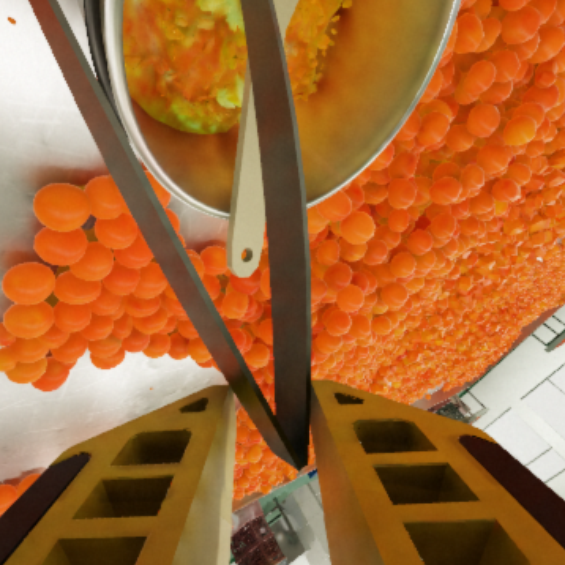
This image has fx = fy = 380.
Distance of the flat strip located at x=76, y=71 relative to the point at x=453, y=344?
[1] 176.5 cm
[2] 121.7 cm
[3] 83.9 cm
[2]

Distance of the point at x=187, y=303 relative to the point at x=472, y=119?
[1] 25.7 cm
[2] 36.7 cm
[2]

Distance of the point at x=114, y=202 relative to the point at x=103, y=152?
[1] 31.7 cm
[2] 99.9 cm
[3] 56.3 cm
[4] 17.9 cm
[4]

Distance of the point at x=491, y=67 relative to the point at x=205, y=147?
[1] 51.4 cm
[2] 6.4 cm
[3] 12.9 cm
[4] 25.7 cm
[4]

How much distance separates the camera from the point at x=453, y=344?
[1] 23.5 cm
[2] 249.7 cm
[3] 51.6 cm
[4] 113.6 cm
[4]

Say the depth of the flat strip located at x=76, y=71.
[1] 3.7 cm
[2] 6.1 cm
[2]

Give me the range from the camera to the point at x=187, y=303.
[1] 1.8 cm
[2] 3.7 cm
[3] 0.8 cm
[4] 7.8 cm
[4]

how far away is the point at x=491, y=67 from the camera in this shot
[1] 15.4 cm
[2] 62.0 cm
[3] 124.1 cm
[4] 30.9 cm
[4]

